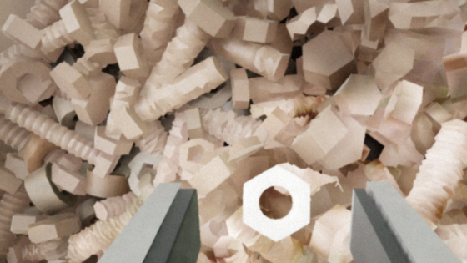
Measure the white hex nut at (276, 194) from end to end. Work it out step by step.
Real size ~ 1.5 cm
Edges: (276, 165), (276, 241)
Apparent size = 241 - 165 = 76 px
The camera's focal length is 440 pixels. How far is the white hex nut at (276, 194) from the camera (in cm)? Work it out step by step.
Distance from the camera = focal length * real size / apparent size = 440 * 1.5 / 76 = 8.7 cm
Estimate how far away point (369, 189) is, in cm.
7.9
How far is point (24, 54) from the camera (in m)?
0.11
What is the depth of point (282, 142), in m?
0.12
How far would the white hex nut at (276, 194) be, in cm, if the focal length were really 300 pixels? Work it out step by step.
Distance from the camera = focal length * real size / apparent size = 300 * 1.5 / 76 = 5.9 cm
